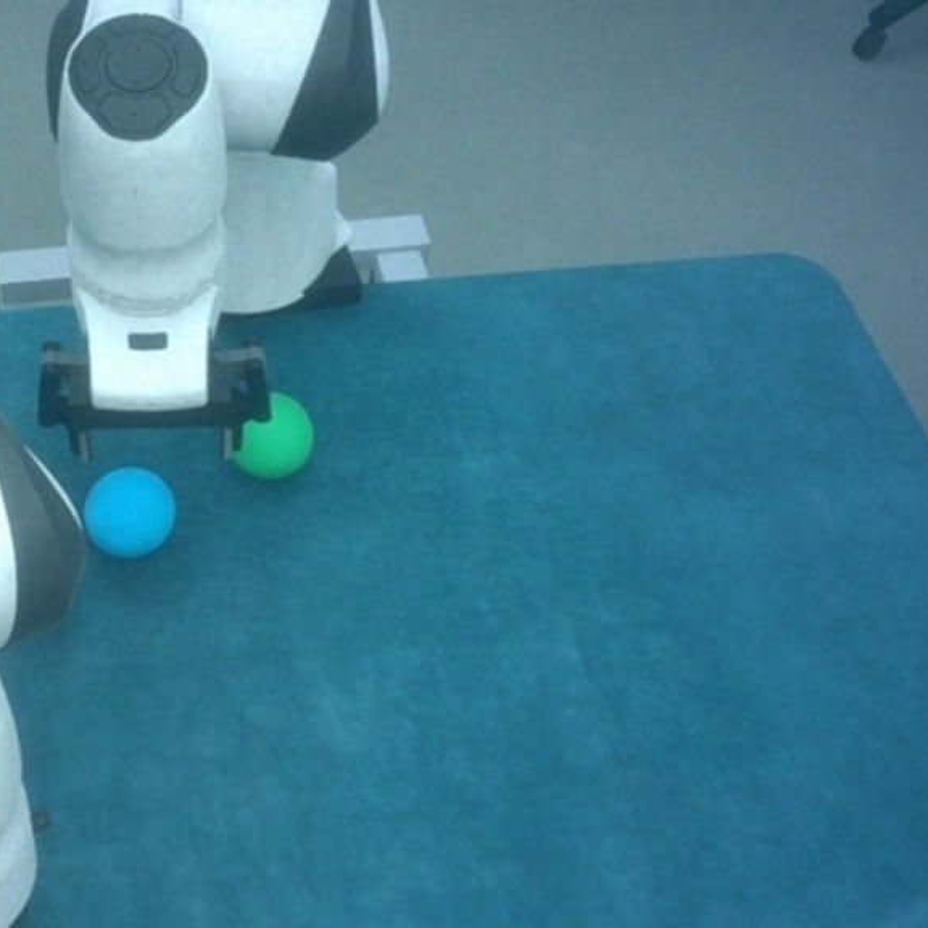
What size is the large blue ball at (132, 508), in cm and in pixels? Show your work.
Physical size ≈ 6.2 cm
Edge pixels: (97, 544), (161, 480)
Apparent size = √((161 − 97)² + (544 − 480)²) = 91 px
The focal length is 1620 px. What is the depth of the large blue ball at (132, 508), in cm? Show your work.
Distance from the camera = focal length × physical size ÷ apparent size = 1620 × 6.2 ÷ 91 = 110.4 cm
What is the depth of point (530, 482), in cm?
119.0
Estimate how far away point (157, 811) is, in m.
1.008
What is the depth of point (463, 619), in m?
1.108
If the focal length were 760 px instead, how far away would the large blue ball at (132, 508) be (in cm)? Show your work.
Distance from the camera = focal length × physical size ÷ apparent size = 760 × 6.2 ÷ 91 = 51.8 cm
